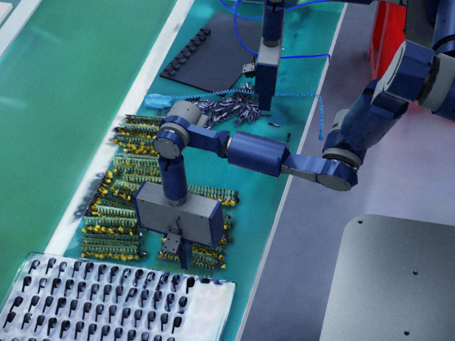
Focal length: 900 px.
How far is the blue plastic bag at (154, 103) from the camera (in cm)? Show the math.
Physical size ≈ 6.3 cm
Edge pixels: (144, 103), (171, 103)
Size in pixels = 171 - 144 = 27 px
Distance = focal length * physical size / size in pixels = 900 * 6.3 / 27 = 210.0 cm
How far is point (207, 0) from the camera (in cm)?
244.4
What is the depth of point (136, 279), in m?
1.78
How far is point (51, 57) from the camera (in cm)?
232.9
